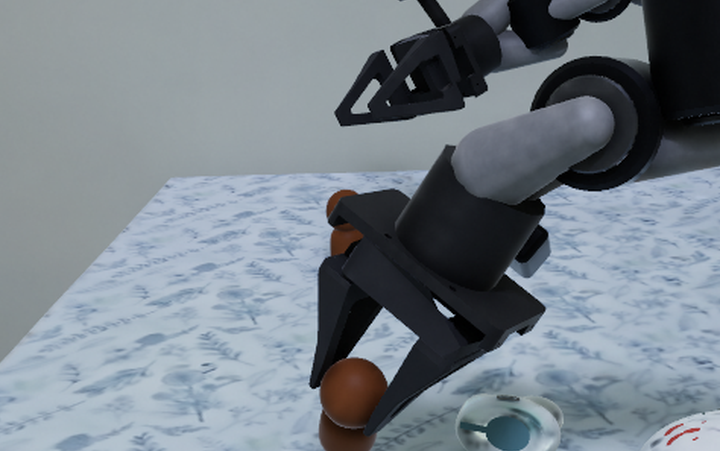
Q1. The spot at [430, 219] is it farther from camera than the spot at [590, 5]? Yes or no?
A1. no

Q2. Distance of the spot at [540, 231] from the lens in cm?
A2. 62.4 cm

Q3. Could you work out the distance between the spot at [540, 231] and the spot at [678, 96] in cm?
A3. 15.4 cm

Q4. What is the distance between the camera and the spot at [678, 96] in cm?
A4. 48.5 cm

Q5. depth from camera for the spot at [617, 8]
Report lengths in cm.
A5. 105.1 cm

Q6. Which one is deeper in the image, the spot at [485, 305] or the spot at [541, 26]?
A6. the spot at [541, 26]

